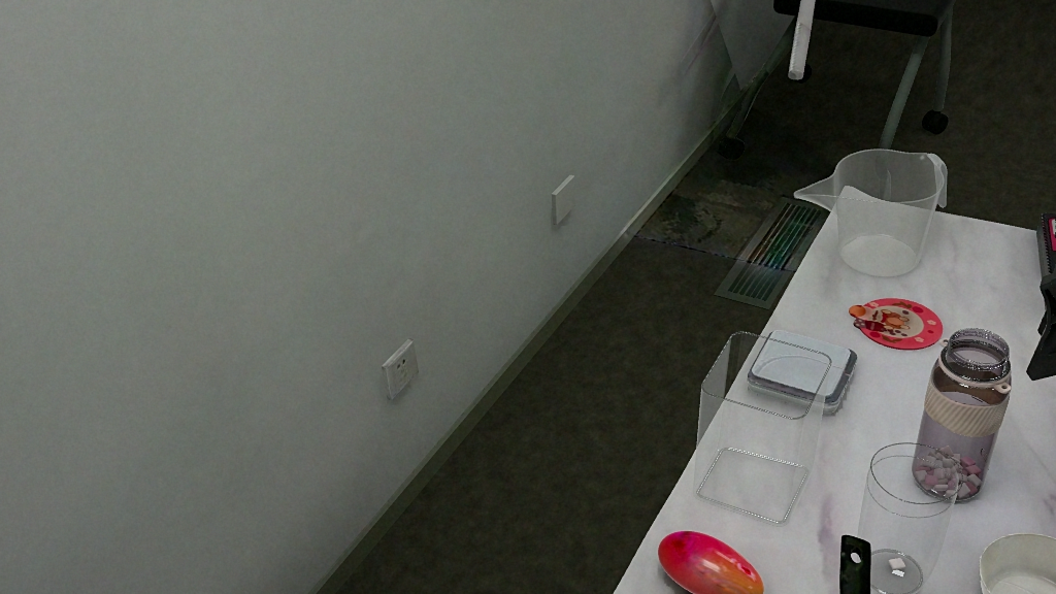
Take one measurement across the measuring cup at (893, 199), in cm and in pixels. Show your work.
Real size ≈ 18.4 cm
Opposite edges: (838, 242), (943, 162)
Size in the image = √((943 - 838)² + (242 - 162)²) = 132 px
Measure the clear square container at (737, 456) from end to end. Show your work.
Real size ≈ 20.4 cm
Opposite edges: (741, 515), (772, 338)
Size in the image = √((772 - 741)² + (515 - 338)²) = 180 px
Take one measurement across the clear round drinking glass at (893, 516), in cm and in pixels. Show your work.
Real size ≈ 8.4 cm
Opposite edges: (862, 506), (946, 533)
Size in the image = √((946 - 862)² + (533 - 506)²) = 88 px
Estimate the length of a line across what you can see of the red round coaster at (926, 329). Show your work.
Real size ≈ 11.3 cm
Opposite edges: (856, 319), (942, 328)
Size in the image = √((942 - 856)² + (328 - 319)²) = 86 px
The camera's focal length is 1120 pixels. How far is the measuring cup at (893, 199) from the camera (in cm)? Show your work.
Depth = focal length · real size / size in the image = 1120 · 18.4 / 132 = 156.1 cm
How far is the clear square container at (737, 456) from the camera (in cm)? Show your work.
Depth = focal length · real size / size in the image = 1120 · 20.4 / 180 = 126.9 cm
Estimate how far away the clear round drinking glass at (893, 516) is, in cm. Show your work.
Depth = focal length · real size / size in the image = 1120 · 8.4 / 88 = 106.9 cm
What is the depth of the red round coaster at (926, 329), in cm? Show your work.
Depth = focal length · real size / size in the image = 1120 · 11.3 / 86 = 147.2 cm
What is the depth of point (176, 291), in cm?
154.0
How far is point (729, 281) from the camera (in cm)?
284.1
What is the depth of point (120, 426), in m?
1.511
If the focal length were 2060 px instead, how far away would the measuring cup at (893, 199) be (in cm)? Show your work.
Depth = focal length · real size / size in the image = 2060 · 18.4 / 132 = 287.2 cm
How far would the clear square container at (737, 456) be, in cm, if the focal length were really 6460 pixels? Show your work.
Depth = focal length · real size / size in the image = 6460 · 20.4 / 180 = 732.1 cm
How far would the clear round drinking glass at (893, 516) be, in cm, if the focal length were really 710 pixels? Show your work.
Depth = focal length · real size / size in the image = 710 · 8.4 / 88 = 67.8 cm
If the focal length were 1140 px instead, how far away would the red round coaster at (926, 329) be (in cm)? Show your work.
Depth = focal length · real size / size in the image = 1140 · 11.3 / 86 = 149.8 cm
